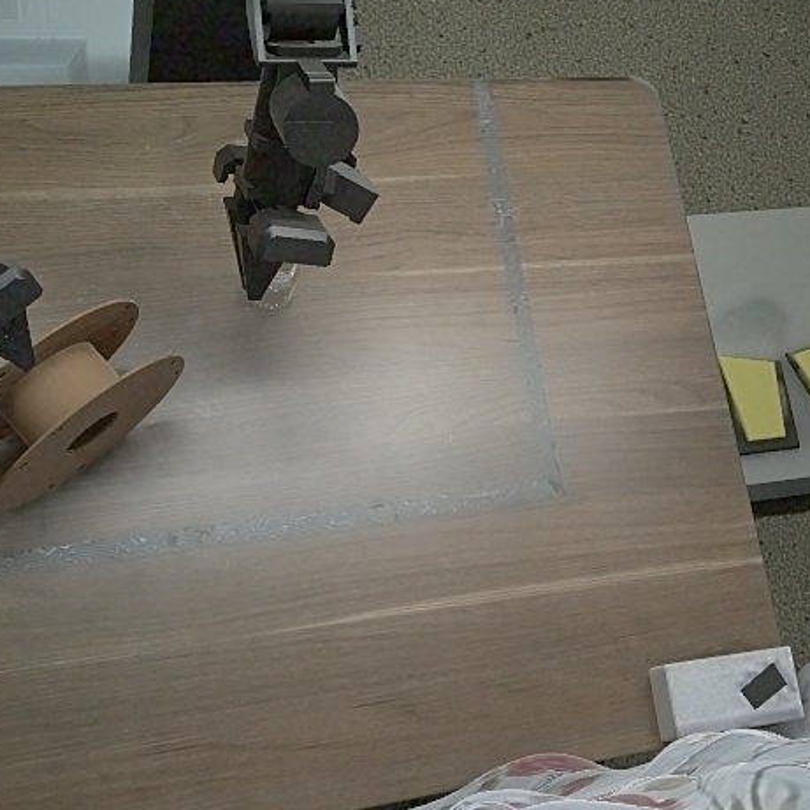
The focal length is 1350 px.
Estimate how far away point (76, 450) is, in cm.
117.7
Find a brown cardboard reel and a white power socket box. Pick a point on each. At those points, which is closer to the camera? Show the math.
Brown cardboard reel: at (50, 410), depth ≈ 111.8 cm
White power socket box: at (768, 672), depth ≈ 133.0 cm
Comparison: 111.8 < 133.0
Closer to the camera: brown cardboard reel
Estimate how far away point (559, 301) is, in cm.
144.8
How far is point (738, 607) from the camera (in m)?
1.40
